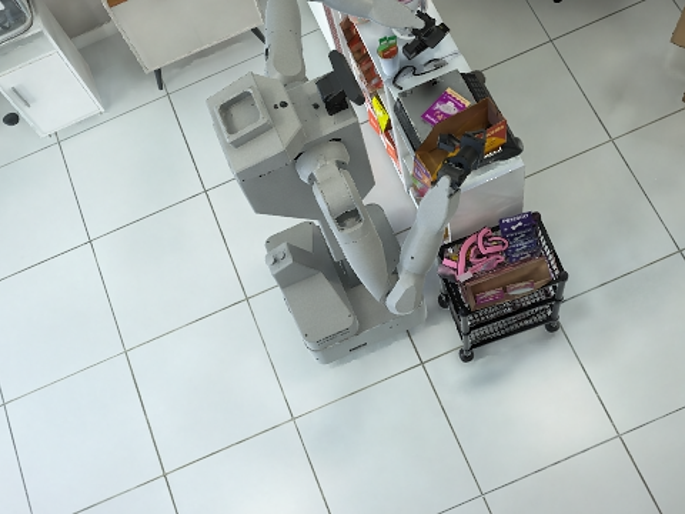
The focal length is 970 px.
what is distance of the black wheeled basket trolley seen at (x=551, y=300) to the camera
Options: 3.60 m | 6.01 m
-> 3.60 m
What depth would a depth sensor at the camera report for the surface at (x=183, y=193)?
Options: 4.40 m | 2.14 m
-> 4.40 m
For this image, determine the depth of the dark blue packet seen at (x=507, y=222).
Options: 5.96 m | 3.48 m
-> 3.48 m
